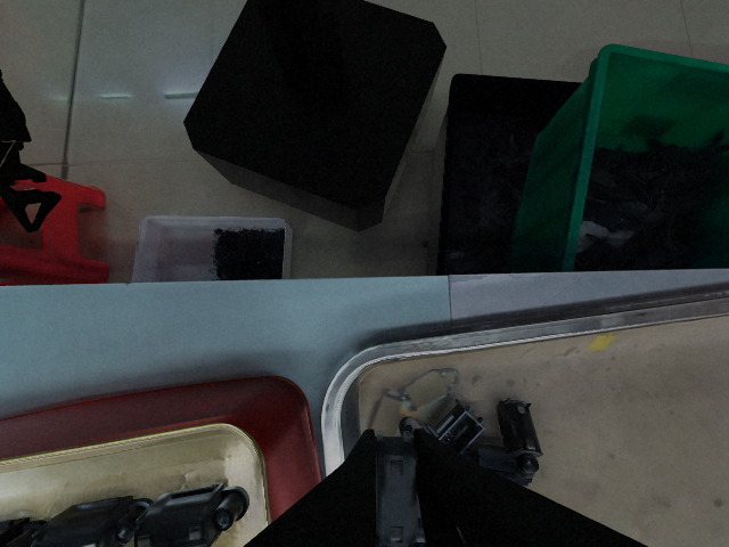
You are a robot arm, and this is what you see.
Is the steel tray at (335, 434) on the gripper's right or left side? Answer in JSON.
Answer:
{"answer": "left"}
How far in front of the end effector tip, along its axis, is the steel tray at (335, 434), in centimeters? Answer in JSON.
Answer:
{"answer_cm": 5.4}
